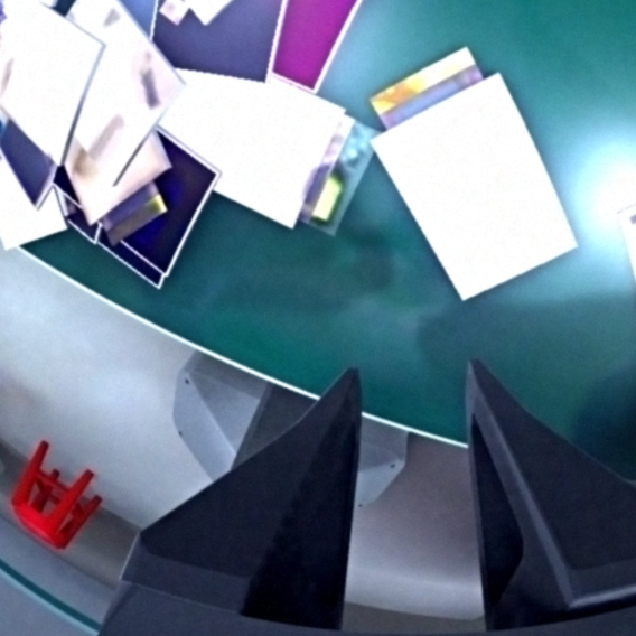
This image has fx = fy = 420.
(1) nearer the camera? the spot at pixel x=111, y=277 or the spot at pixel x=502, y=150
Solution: The spot at pixel x=502, y=150.
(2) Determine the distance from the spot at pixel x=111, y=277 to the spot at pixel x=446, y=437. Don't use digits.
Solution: Seventeen centimetres.
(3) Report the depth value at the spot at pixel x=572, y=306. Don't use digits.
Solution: Fourteen centimetres.
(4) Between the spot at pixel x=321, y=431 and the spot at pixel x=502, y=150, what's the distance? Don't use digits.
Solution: Nine centimetres.
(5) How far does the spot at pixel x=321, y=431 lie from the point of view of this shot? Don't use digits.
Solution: Eight centimetres.
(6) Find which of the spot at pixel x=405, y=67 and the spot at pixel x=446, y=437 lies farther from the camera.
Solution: The spot at pixel x=446, y=437.
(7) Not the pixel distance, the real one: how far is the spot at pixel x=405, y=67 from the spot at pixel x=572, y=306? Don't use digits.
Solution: Ten centimetres.
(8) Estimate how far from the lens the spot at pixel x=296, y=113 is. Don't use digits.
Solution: Twelve centimetres.
